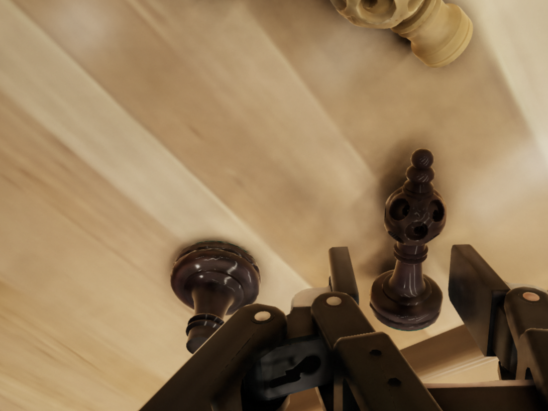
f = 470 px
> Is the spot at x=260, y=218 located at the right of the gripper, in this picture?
no
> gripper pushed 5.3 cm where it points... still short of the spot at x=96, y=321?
no
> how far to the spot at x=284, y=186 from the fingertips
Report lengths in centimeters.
5.1 cm
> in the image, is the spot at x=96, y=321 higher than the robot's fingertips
no
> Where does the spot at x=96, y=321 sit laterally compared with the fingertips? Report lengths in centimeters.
left by 13.0 cm
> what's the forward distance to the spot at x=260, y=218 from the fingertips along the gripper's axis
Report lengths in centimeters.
1.5 cm
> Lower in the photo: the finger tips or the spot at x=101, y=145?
the finger tips
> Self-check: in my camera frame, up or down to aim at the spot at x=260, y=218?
up
